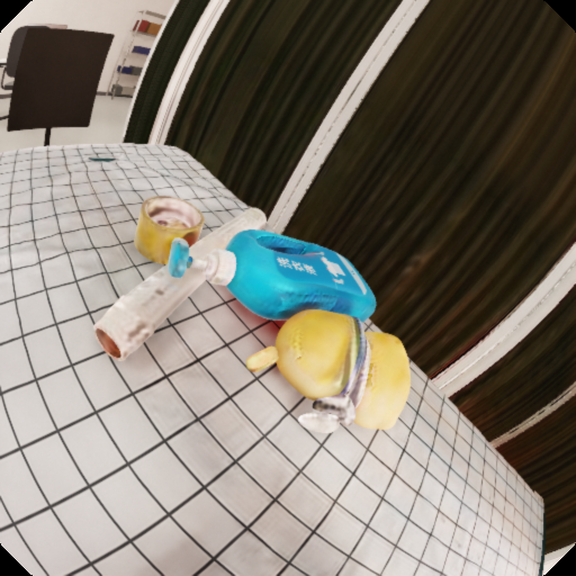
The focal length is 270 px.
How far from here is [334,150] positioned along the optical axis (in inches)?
18.83

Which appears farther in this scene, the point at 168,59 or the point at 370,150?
the point at 168,59

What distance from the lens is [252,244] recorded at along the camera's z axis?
0.287 m

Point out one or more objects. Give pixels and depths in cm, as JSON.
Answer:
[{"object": "blue detergent bottle", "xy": [289, 270], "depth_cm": 28.2}, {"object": "yellow plush toy", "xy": [351, 354], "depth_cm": 23.7}, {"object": "yellow tape roll", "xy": [149, 237], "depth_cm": 28.0}, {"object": "office chair", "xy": [71, 80], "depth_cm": 55.6}]

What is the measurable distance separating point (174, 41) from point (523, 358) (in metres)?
1.400

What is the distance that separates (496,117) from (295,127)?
405 mm

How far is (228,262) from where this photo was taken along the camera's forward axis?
0.831 ft

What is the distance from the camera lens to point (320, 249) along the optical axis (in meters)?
0.386

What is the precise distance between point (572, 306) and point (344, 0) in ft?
2.600

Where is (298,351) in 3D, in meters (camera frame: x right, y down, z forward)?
(0.010, 0.057, 0.233)

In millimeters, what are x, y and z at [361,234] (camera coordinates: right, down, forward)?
(145, -105, 502)

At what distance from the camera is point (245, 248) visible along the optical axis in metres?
0.279

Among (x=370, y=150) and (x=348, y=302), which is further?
(x=370, y=150)

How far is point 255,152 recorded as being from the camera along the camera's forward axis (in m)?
0.570

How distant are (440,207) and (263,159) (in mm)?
396

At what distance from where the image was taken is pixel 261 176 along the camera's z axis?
0.582 meters

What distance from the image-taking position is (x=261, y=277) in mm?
258

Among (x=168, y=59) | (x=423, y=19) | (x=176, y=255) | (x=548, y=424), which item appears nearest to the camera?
(x=176, y=255)
